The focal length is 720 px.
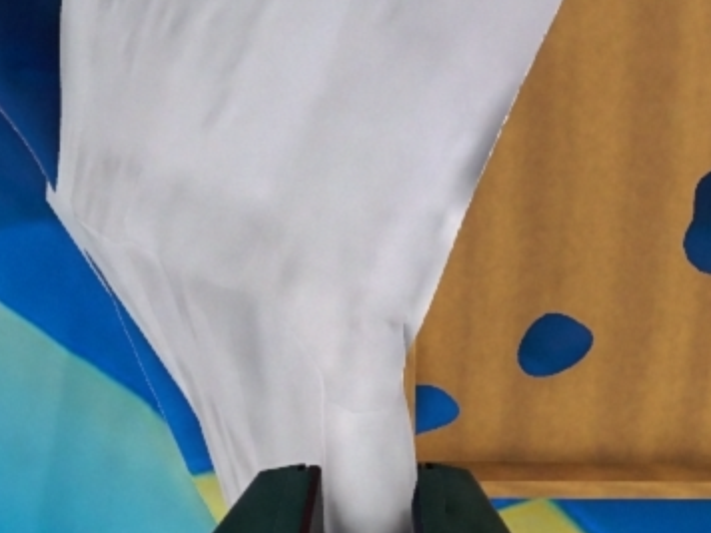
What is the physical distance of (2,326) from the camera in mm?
324

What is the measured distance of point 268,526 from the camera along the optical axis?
0.079 metres

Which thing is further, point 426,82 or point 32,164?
point 32,164

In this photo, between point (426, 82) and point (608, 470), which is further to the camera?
point (608, 470)

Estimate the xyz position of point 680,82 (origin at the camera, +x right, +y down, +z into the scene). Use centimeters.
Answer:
(12.8, -7.2, 27.9)

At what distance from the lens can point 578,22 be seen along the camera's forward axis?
276 millimetres

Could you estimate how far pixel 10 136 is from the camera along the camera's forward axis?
0.305 m

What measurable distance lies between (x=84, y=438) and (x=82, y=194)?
15.7 cm

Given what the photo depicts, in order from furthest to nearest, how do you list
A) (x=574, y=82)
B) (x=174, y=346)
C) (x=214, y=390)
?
(x=574, y=82) > (x=174, y=346) > (x=214, y=390)

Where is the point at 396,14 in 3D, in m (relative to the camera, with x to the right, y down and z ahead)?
(0.007, -0.043, 0.124)

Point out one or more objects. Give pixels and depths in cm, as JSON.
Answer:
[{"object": "wooden tray wall", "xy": [534, 484], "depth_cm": 30.2}]

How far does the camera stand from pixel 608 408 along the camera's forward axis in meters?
0.311

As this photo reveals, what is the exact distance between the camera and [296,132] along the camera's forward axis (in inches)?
5.32

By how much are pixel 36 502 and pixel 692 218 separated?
0.315 metres

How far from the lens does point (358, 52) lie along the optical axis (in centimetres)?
12.9

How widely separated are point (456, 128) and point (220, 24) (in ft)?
0.290

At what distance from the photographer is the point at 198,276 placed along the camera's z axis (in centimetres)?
14.2

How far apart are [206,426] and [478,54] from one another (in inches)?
4.75
